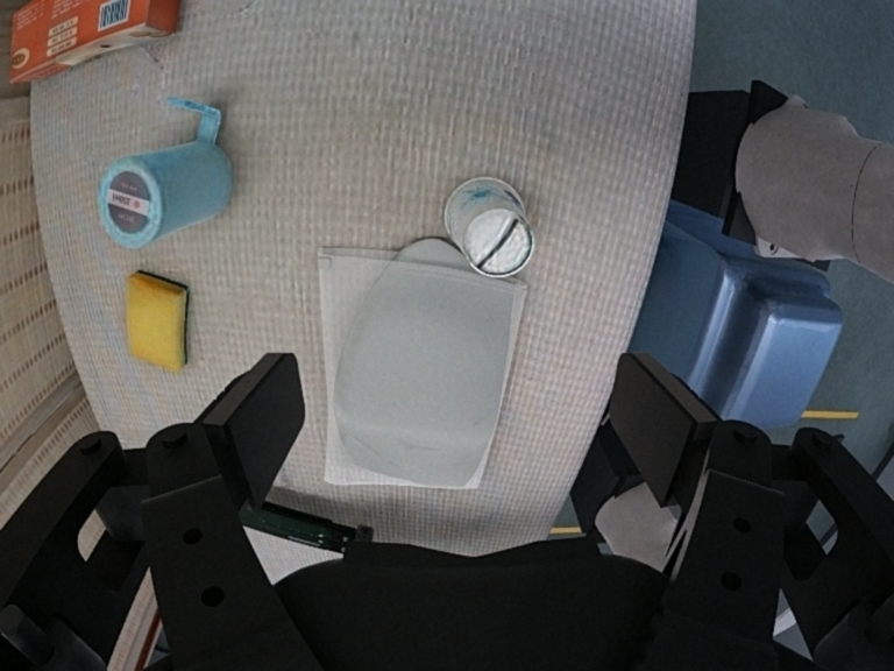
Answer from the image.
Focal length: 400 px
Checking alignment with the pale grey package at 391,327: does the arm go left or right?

The answer is left.

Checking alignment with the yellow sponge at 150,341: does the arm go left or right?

The answer is left.

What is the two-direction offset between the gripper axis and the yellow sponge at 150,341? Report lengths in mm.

In the gripper's own frame, pointing the fingers straight at the yellow sponge at 150,341 calls for a shift of 320 mm left and 82 mm down.

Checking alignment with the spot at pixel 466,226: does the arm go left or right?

The answer is right.

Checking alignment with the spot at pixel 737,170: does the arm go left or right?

The answer is right.

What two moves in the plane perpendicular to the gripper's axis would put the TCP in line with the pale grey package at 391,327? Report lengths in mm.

The gripper should go 50 mm left and 67 mm down.

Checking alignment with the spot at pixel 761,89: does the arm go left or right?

The answer is right.

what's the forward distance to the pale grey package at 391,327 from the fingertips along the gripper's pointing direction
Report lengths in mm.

I'd say 223 mm.

